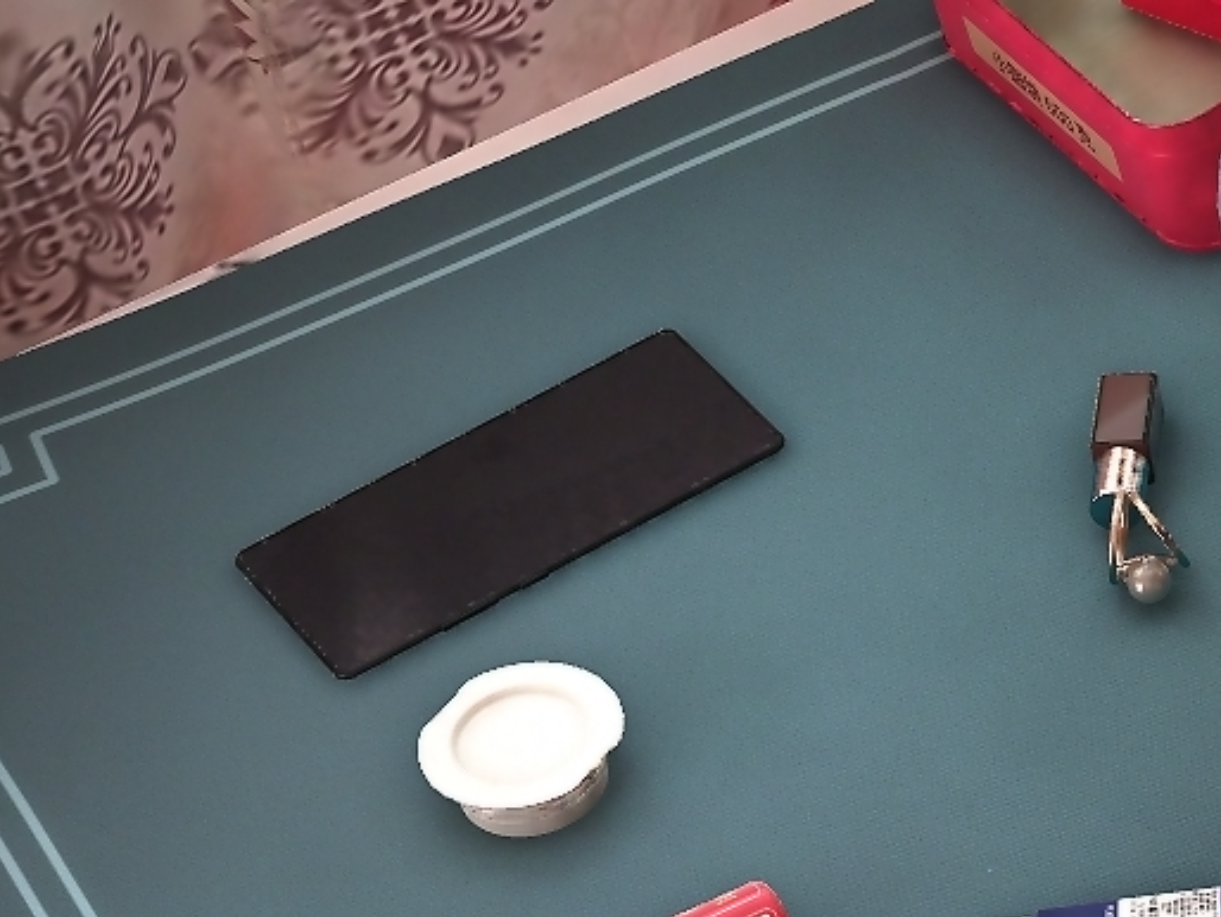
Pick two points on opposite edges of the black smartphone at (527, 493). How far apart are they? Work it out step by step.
Actual size ≈ 17.8 cm
Endpoints: (285, 621), (733, 385)
Apparent size = √((733 − 285)² + (621 − 385)²) = 506 px
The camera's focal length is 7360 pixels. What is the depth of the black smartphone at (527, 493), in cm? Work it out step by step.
Depth = focal length × actual size / apparent size = 7360 × 17.8 / 506 = 258.9 cm
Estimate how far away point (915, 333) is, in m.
2.54
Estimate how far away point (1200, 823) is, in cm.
234.2
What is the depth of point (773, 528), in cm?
248.2
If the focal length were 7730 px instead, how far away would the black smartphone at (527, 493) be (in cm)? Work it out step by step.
Depth = focal length × actual size / apparent size = 7730 × 17.8 / 506 = 271.9 cm
